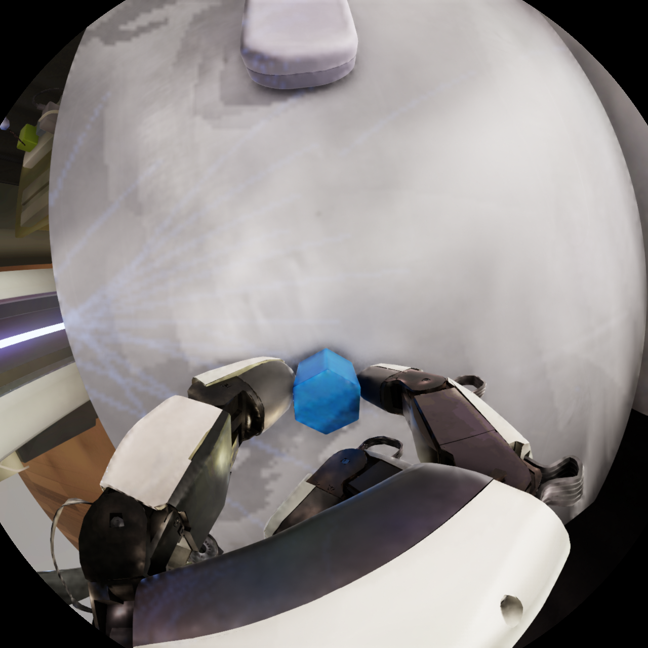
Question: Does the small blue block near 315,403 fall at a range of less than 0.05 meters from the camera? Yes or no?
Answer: no

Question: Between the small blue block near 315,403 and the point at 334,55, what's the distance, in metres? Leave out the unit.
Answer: 0.177

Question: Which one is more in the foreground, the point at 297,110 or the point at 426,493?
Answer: point at 426,493

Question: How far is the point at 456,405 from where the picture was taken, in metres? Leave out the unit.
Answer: 0.071

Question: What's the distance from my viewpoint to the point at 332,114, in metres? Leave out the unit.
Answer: 0.119

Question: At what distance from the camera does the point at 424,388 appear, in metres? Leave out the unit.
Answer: 0.088

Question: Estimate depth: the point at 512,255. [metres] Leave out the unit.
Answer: 0.134

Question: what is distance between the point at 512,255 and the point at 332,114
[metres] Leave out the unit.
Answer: 0.142

